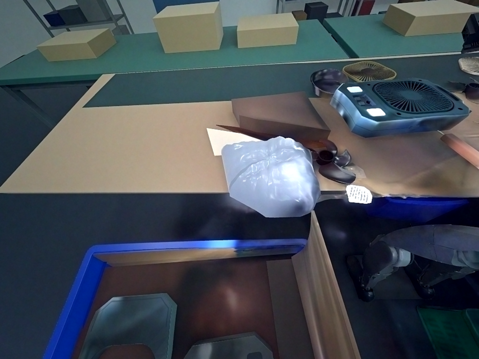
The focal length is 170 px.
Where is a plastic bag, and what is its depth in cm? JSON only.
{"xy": [285, 166], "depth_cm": 32.0}
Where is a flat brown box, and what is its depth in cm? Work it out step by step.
Location: (283, 111)
Opposite edges: (231, 103), (322, 118)
Span in the image = √((322 − 231)² + (118 − 103)²) = 92 px
Real span ≈ 25.8 cm
Distance from the camera = focal length × real span / span in the image = 170 × 25.8 / 92 = 47.7 cm
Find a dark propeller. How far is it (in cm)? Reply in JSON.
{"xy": [349, 176], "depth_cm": 36.8}
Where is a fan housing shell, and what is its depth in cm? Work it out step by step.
Location: (150, 311)
Opposite edges: (89, 326), (174, 326)
Span in the image = 174 − 89 = 85 px
Real span ≈ 21.1 cm
Distance from the camera = focal length × real span / span in the image = 170 × 21.1 / 85 = 42.2 cm
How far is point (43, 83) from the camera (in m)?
0.923
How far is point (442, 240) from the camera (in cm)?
43.9
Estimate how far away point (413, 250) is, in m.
0.517
